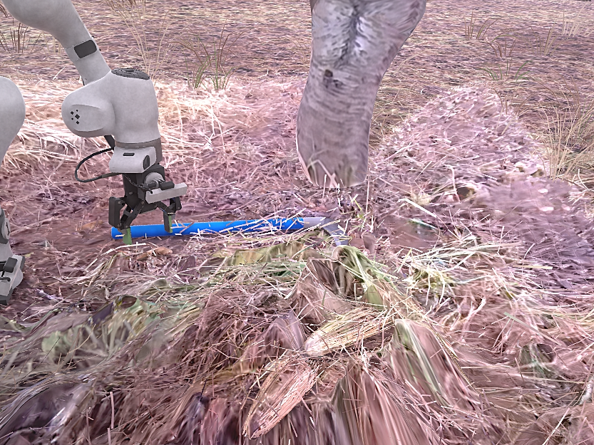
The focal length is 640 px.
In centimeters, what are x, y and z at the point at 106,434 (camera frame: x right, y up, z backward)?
(-26.5, -29.6, -88.0)

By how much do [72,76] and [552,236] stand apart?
6.599ft

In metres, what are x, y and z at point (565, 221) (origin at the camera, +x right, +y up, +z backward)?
(0.690, 0.002, -1.630)

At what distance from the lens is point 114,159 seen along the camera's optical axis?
1.19 metres

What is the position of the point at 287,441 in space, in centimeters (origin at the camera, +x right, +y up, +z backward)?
(-1.2, -28.4, -81.5)

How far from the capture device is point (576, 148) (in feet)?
6.72

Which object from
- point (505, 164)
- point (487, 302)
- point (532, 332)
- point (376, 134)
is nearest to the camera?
point (532, 332)

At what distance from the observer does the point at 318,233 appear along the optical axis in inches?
57.66

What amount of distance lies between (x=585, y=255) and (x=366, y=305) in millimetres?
708

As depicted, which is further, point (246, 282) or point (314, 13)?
point (314, 13)

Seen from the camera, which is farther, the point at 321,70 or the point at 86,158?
the point at 321,70

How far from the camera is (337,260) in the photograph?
1072mm

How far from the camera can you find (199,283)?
123.0 centimetres

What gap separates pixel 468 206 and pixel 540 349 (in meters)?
0.64

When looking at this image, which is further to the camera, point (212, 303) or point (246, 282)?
point (246, 282)

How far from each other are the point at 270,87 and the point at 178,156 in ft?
2.89

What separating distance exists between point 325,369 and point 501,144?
1459 mm

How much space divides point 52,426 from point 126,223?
0.49 metres

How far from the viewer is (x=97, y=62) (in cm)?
128.0

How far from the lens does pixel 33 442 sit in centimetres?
84.3

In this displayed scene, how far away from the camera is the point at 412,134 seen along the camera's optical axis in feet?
7.19

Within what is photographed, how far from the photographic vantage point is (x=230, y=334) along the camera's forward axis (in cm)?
91.1

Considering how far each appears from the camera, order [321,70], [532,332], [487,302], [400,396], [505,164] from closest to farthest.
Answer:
1. [400,396]
2. [532,332]
3. [487,302]
4. [321,70]
5. [505,164]
